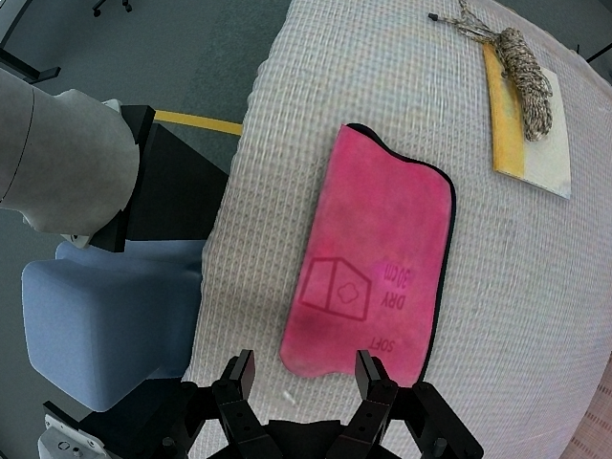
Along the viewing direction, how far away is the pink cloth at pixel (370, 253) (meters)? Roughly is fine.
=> 0.24 m
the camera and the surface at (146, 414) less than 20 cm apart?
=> no
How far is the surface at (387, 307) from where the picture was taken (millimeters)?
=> 244 mm
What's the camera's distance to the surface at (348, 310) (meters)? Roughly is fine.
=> 0.24 m
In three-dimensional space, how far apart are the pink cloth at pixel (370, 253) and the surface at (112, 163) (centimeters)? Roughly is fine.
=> 27 cm
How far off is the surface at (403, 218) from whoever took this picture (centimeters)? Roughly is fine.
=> 24 cm
